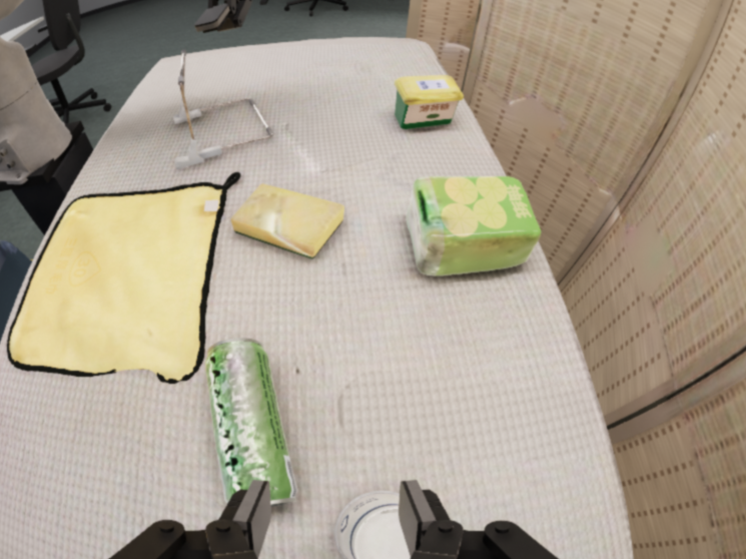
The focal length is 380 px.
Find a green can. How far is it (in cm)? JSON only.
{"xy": [260, 430], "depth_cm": 25.6}
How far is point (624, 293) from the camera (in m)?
0.60
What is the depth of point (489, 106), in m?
0.84
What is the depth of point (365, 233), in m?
0.45
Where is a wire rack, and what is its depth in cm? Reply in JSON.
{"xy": [207, 152], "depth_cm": 54.4}
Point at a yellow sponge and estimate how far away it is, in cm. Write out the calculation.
Pixel: (274, 206)
Opposite edges: (243, 203), (333, 233)
Size in pixels = sqrt((333 - 243)^2 + (233 - 203)^2) = 95 px
Real size ≈ 11.4 cm
Depth = focal length * real size / size in pixels = 380 * 11.4 / 95 = 45.6 cm
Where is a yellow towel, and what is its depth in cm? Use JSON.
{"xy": [120, 255], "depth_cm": 42.9}
